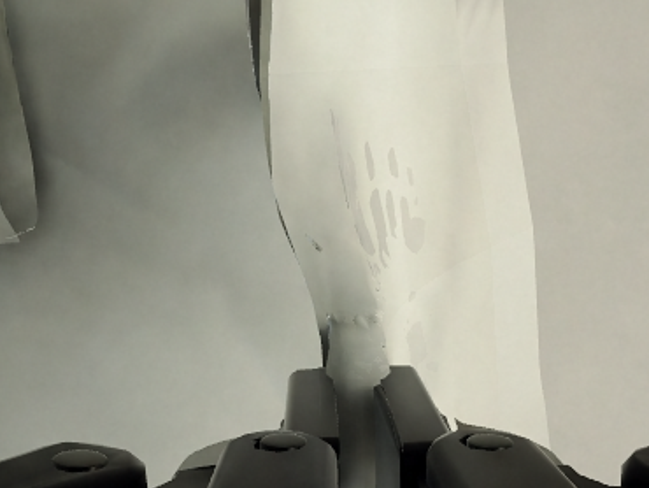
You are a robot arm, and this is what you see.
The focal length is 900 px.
Measured from the camera, pixel column 51, row 104 is 32.8 cm away.
The distance from the camera to pixel column 256, row 55 is 14.4 cm.
Between pixel column 160, row 162 and pixel column 374, row 67, the one closer to the camera is pixel column 374, row 67.
The z-distance from the camera to pixel column 120, row 97 is 32.8 cm.
Measured in 3D, the distance from pixel column 374, row 67 to pixel column 51, row 104 is 20.2 cm.
